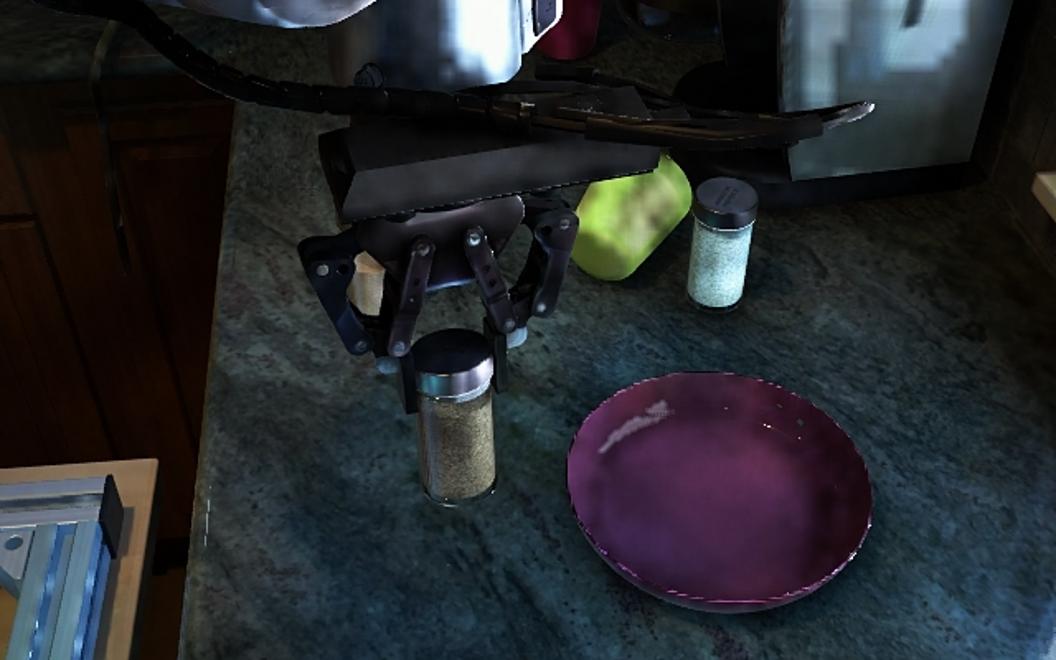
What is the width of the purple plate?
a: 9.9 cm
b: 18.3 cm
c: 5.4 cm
b
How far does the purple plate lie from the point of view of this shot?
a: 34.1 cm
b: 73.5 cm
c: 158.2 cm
b
